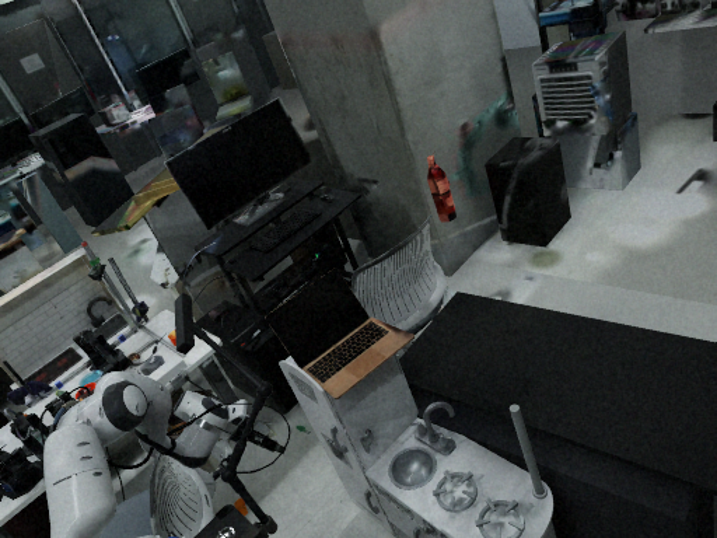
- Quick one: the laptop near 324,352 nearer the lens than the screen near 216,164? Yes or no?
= Yes.
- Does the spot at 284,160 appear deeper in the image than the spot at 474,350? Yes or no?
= Yes.
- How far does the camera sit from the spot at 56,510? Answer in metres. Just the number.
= 1.03
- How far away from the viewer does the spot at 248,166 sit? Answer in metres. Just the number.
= 3.19
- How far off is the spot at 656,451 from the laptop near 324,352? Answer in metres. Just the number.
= 1.00
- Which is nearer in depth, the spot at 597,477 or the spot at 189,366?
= spot at 597,477
